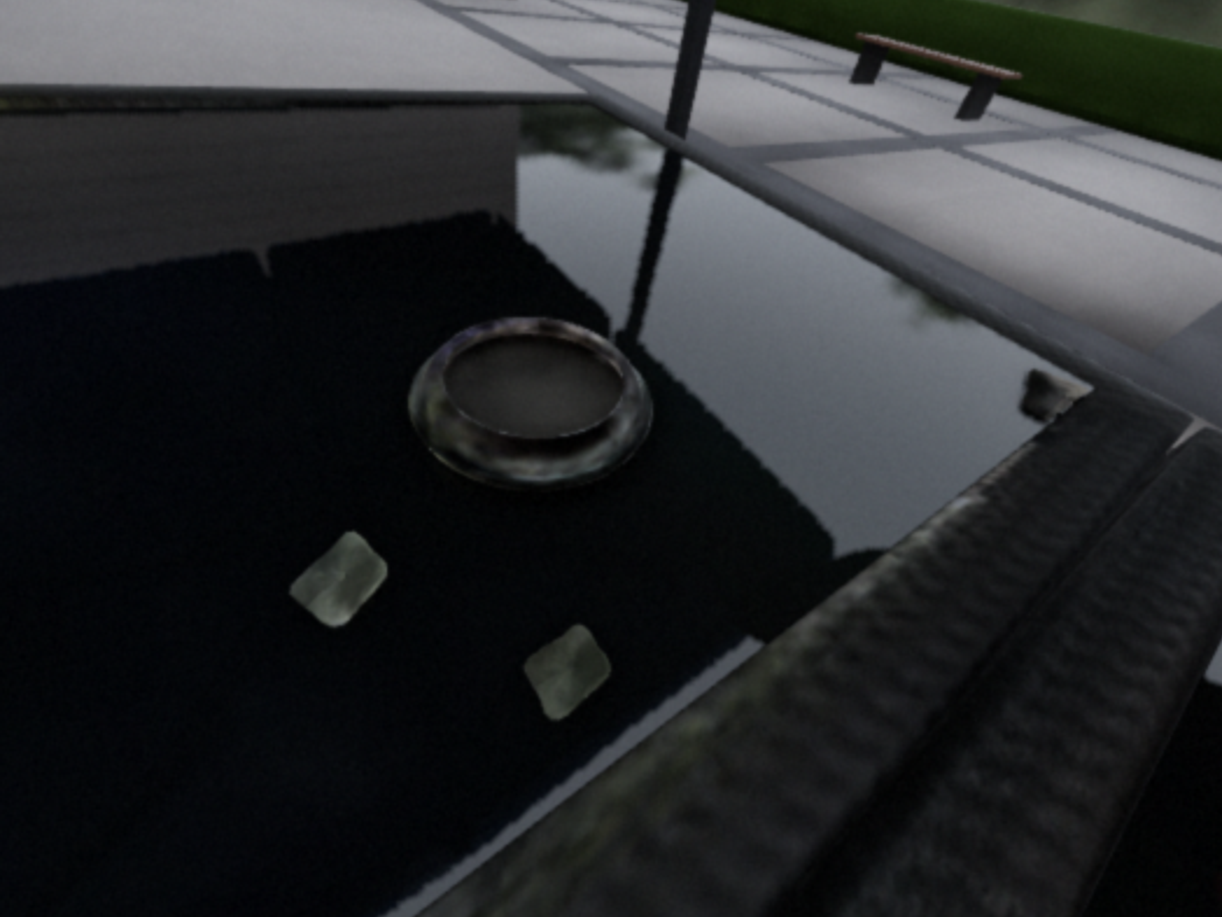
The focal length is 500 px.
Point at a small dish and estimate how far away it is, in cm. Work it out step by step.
Pixel: (530, 402)
Edge pixels: (408, 404), (652, 404)
Apparent size = 652 − 408 = 244 px
Real size ≈ 11.9 cm
Distance = focal length × real size ÷ apparent size = 500 × 11.9 ÷ 244 = 24.4 cm
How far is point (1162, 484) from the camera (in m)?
0.28
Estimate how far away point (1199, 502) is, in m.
0.28
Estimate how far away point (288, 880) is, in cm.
12.5
